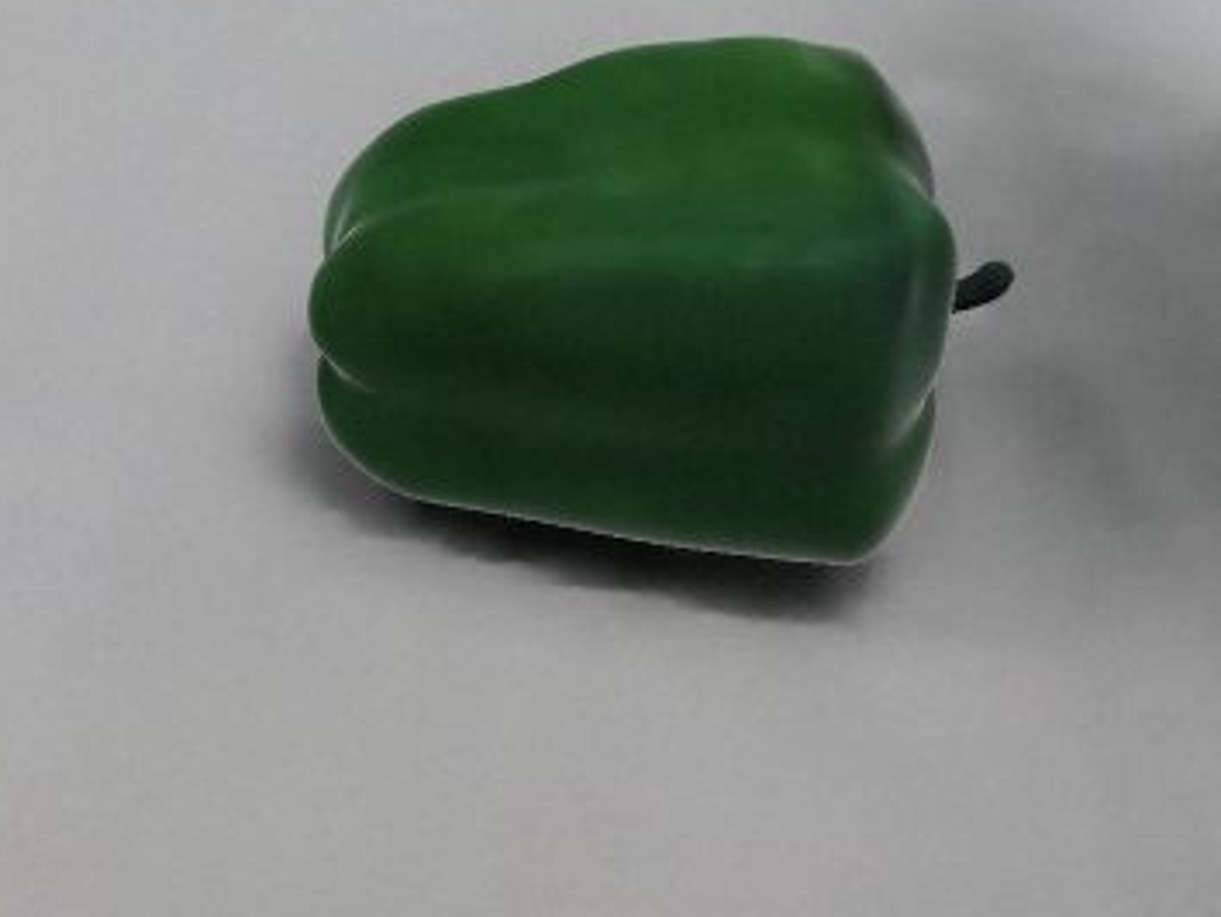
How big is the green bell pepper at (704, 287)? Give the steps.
True size ~ 9.2 cm
Opposite edges: (324, 220), (948, 330)
Apparent size = sqrt((948 - 324)**2 + (330 - 220)**2) = 634 px
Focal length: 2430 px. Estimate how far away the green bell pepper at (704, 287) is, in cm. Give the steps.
Distance from the camera = focal length * true size / apparent size = 2430 * 9.2 / 634 = 35.3 cm
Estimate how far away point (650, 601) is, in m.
0.365
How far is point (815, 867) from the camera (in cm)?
33.3
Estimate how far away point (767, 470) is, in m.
0.343
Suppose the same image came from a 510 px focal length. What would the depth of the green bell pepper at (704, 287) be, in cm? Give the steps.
Distance from the camera = focal length * true size / apparent size = 510 * 9.2 / 634 = 7.4 cm
